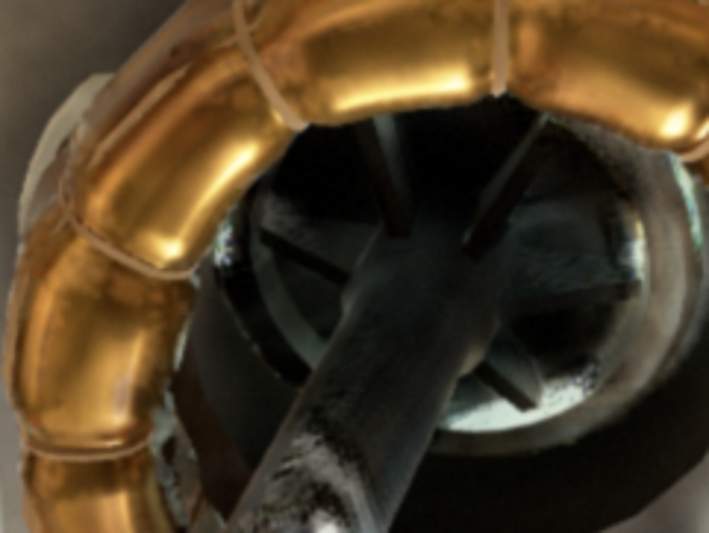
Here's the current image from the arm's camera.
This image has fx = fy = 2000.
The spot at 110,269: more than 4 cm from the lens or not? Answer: Yes
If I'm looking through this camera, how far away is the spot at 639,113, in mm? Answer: 99 mm
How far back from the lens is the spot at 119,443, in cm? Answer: 10.8 cm
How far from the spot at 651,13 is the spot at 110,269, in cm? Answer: 3.0 cm
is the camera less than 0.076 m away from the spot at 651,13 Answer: No
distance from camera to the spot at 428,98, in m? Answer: 0.100 m
